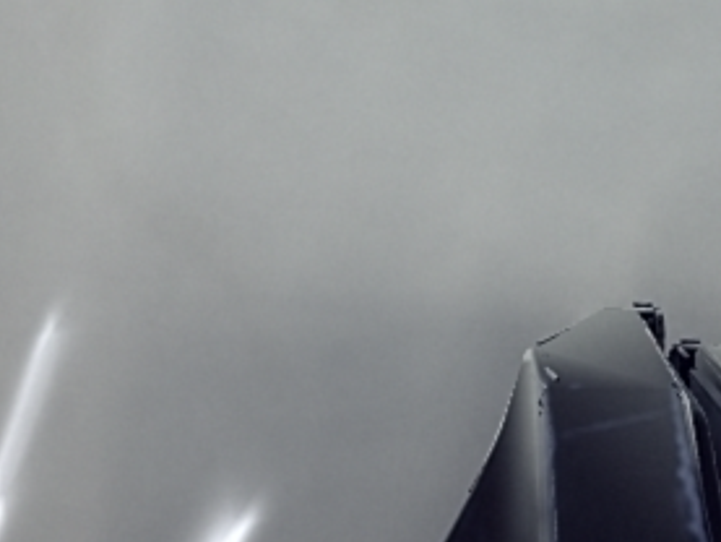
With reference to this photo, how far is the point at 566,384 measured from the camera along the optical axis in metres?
0.082

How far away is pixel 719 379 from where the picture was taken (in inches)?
3.66

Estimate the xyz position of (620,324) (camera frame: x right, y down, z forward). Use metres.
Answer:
(0.016, 0.003, 0.102)

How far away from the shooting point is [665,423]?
7.8cm

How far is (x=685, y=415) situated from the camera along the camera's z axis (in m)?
0.078

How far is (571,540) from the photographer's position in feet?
0.230

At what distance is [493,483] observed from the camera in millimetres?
85

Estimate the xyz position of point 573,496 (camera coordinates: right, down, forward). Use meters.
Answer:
(0.009, 0.010, 0.073)

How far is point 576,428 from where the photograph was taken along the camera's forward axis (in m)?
0.078

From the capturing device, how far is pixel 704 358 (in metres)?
0.102

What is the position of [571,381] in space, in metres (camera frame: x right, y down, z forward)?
(0.010, 0.006, 0.083)

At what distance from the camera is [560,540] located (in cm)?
7.0
